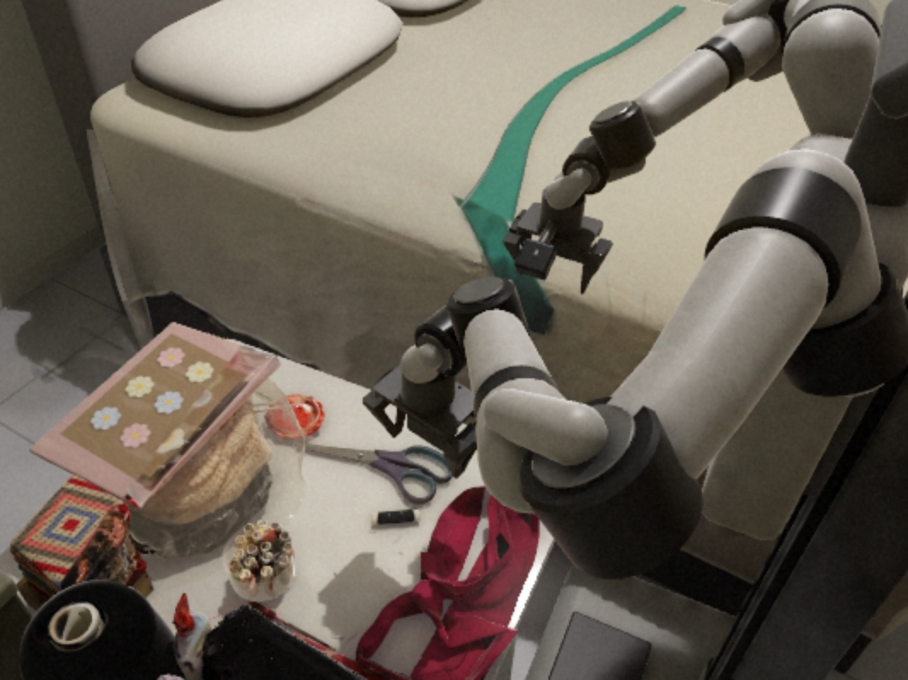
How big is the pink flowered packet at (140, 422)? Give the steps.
Actual span ≈ 24.8 cm
Opposite edges: (85, 478), (224, 339)
Apparent span = sqrt((224 - 85)^2 + (478 - 339)^2) = 197 px
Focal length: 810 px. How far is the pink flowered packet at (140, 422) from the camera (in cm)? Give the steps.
Distance from the camera = focal length * actual span / apparent span = 810 * 24.8 / 197 = 102.0 cm
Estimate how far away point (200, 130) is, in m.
1.669
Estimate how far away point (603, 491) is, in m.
0.414
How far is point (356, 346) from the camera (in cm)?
172.4
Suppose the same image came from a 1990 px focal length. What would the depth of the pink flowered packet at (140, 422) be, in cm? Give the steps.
Distance from the camera = focal length * actual span / apparent span = 1990 * 24.8 / 197 = 250.5 cm
